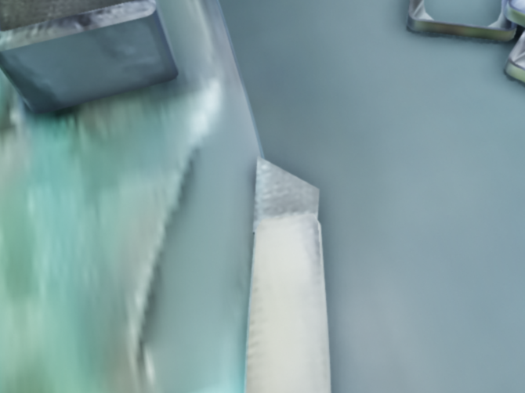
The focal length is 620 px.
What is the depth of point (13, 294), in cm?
18.9
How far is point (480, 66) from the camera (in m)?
0.231
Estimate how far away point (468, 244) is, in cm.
19.9
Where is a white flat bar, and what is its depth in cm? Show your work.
Location: (286, 320)
Opposite edges: (248, 314), (326, 314)
Span in pixels = 326 - 248 = 78 px
True span: about 2.2 cm
Distance from the camera = focal length * true span / span in pixels = 620 * 2.2 / 78 = 17.5 cm
